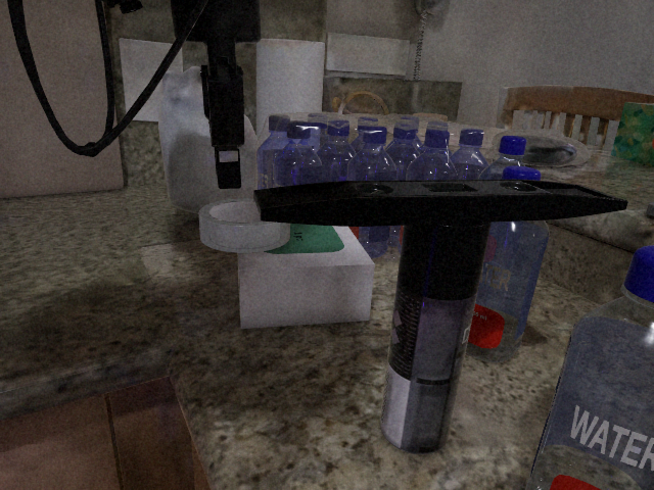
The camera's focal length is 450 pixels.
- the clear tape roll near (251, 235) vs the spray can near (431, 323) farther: The clear tape roll.
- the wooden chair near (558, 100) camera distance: 40.8 inches.
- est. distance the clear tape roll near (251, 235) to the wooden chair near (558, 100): 35.2 inches.
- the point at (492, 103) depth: 55.7 inches.
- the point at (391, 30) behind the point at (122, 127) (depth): 35.2 inches.
